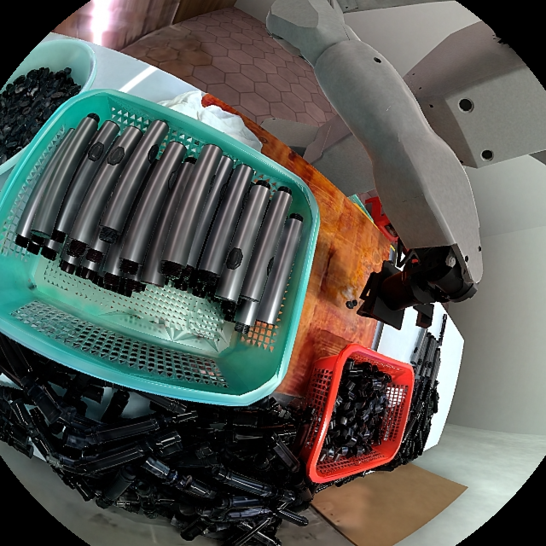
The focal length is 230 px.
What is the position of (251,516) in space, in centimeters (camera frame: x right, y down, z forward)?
(-3.3, 36.5, 19.5)

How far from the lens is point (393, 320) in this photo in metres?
0.319

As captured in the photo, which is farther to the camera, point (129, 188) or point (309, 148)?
point (309, 148)

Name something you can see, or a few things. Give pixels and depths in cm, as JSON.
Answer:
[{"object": "green basket", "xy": [243, 367], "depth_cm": 28.0}, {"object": "red basket", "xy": [403, 382], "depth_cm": 47.4}, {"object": "black plastic tube", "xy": [233, 479], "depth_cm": 19.8}]

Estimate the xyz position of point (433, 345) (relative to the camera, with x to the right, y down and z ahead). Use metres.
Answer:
(0.589, 0.267, 0.653)

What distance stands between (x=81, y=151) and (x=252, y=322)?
0.933ft

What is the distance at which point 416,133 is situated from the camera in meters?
0.174

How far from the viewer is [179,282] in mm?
254

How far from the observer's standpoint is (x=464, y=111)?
0.707 feet

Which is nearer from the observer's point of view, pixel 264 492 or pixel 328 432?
pixel 264 492

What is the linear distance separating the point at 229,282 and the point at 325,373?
0.254 metres

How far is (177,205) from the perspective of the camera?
0.211 metres

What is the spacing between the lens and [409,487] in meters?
0.397

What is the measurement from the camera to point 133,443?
7.03 inches

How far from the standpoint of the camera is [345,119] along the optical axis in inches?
8.81

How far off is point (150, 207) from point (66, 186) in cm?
10.4

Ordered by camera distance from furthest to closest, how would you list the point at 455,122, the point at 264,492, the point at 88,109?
1. the point at 455,122
2. the point at 264,492
3. the point at 88,109

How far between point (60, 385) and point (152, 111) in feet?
1.196
